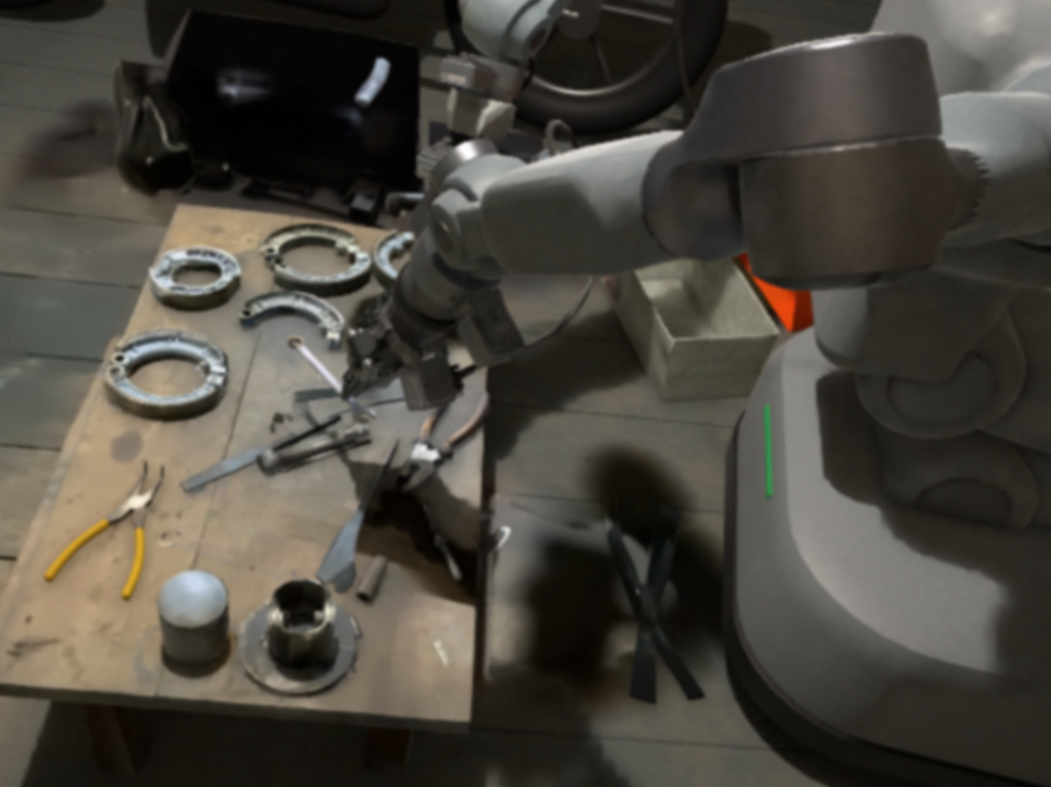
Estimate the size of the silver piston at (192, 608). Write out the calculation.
Real size ≈ 8.0 cm
Edges: (192, 570), (192, 663)
Size in the image = 663 - 570 = 93 px
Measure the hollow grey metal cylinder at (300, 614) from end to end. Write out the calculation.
Real size ≈ 8.0 cm
Edges: (300, 577), (300, 670)
Size in the image = 670 - 577 = 93 px
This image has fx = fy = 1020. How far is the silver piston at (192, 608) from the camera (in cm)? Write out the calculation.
Depth = focal length · real size / size in the image = 1020 · 8.0 / 93 = 87.7 cm
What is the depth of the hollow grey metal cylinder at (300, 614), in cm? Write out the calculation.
Depth = focal length · real size / size in the image = 1020 · 8.0 / 93 = 87.7 cm
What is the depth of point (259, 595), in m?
0.948
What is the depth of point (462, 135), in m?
1.138
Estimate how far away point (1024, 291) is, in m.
1.060
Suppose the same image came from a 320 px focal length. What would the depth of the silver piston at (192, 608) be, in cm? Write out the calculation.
Depth = focal length · real size / size in the image = 320 · 8.0 / 93 = 27.5 cm
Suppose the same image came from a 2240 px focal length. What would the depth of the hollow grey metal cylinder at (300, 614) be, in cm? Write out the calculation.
Depth = focal length · real size / size in the image = 2240 · 8.0 / 93 = 192.7 cm
